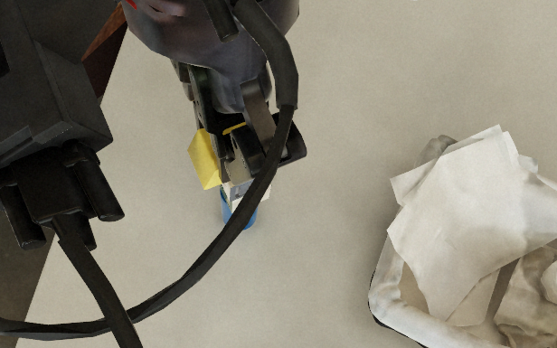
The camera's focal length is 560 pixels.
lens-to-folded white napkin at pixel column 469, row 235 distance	17 in.
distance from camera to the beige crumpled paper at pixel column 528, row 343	17 in.
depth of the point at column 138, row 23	8 in.
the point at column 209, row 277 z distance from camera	18 in.
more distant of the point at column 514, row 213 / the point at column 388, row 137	The point at column 388, row 137.
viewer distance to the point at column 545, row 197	16 in.
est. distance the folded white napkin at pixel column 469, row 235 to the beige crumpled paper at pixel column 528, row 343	4 in.
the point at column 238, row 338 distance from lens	17 in.
